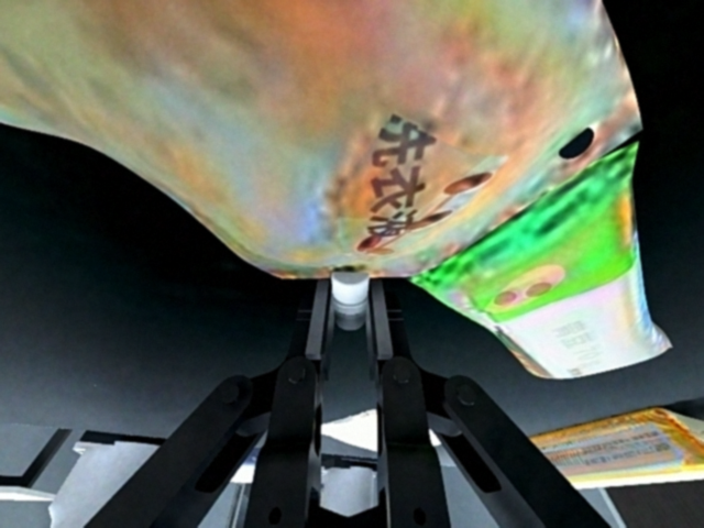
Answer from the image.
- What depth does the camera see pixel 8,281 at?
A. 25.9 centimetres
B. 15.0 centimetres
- B
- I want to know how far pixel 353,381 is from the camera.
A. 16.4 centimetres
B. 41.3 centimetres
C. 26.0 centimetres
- C
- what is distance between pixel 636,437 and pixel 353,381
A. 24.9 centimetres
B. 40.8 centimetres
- B
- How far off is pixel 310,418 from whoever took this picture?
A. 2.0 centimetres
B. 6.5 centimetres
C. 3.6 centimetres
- B
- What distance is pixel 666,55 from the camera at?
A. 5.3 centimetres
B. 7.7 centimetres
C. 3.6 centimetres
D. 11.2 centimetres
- B
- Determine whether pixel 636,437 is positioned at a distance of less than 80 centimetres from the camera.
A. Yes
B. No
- A
